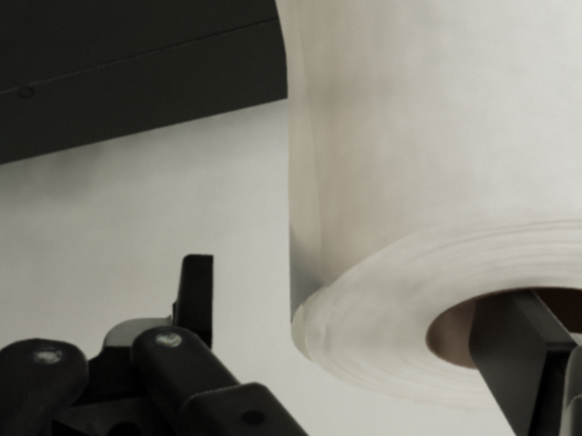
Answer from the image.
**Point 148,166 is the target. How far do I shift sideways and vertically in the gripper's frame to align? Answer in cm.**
8.5 cm left; 8.9 cm down.

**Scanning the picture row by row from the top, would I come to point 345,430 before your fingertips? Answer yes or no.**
No.

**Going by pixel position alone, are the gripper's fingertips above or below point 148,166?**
Below.

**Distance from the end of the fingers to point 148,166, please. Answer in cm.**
44.6 cm.

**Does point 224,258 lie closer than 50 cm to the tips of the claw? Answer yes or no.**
Yes.

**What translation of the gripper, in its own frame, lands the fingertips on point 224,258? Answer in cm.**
2.5 cm left; 13.0 cm down; 33.6 cm forward.

